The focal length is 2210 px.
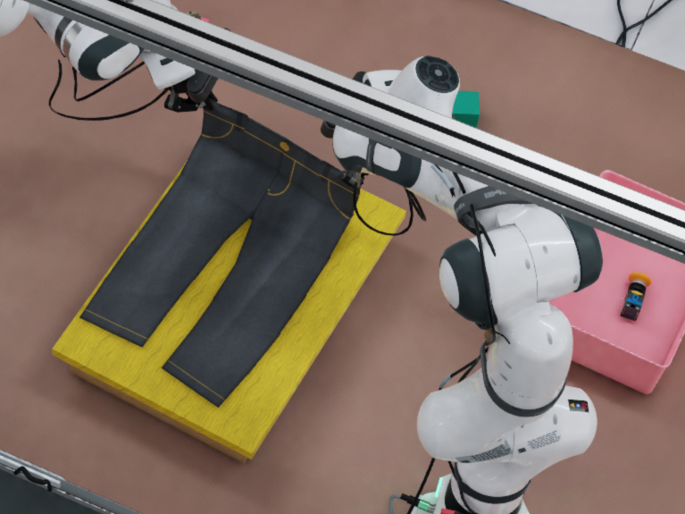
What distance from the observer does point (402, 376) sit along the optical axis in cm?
358.0

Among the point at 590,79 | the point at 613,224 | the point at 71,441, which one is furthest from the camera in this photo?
the point at 590,79

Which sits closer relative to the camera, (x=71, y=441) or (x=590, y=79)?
(x=71, y=441)

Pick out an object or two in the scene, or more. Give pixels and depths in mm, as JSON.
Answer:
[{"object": "yellow platform", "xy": [96, 364], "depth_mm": 3443}, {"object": "denim trousers", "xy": [288, 182], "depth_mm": 3615}]

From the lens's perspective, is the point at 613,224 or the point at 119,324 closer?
the point at 613,224

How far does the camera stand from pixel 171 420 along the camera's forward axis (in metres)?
3.48

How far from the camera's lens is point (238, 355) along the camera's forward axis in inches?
136.58

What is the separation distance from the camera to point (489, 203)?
2899mm

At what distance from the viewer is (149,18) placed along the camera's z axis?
2.45m

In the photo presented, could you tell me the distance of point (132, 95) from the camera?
3833 mm

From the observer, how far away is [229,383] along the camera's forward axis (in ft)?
11.29

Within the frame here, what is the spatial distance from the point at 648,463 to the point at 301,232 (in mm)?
670

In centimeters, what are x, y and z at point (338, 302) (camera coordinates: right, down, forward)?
(-0.7, 7.3, 354.3)

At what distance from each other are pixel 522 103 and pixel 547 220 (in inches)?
40.29

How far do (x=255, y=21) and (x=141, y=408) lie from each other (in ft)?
2.67

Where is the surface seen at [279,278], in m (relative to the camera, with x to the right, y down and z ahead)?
(-0.101, 0.035, 3.552)

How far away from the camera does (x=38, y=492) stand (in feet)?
13.93

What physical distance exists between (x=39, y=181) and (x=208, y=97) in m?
0.36
